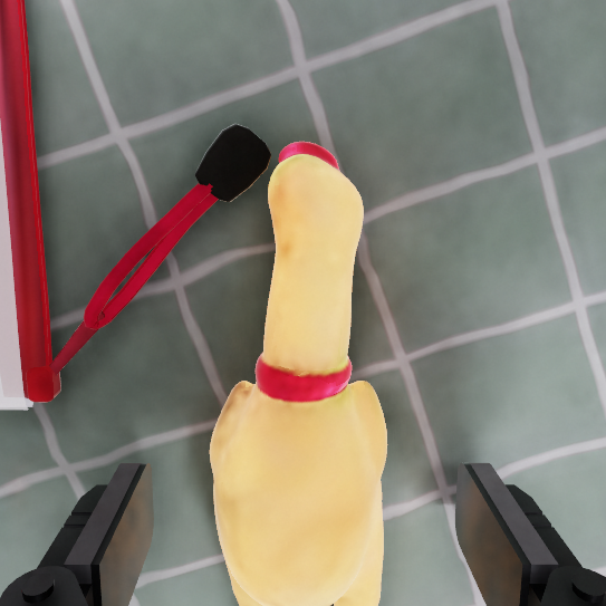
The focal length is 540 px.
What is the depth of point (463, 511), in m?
0.132
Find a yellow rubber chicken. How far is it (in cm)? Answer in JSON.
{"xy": [285, 545], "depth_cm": 11.8}
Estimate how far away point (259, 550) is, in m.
0.119
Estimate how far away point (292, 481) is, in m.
0.116
